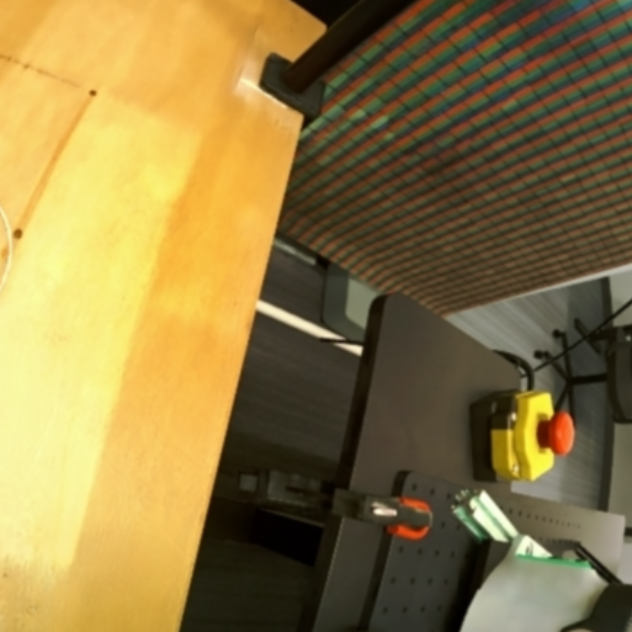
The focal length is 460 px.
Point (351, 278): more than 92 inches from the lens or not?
No.
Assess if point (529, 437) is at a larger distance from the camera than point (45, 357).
Yes.
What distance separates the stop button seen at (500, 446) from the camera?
Around 15.3 inches.
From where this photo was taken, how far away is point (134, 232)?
Maybe 9.3 inches.
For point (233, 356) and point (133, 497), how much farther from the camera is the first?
Close to 2.1 inches.
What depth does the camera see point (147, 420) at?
I'd say 8.7 inches.
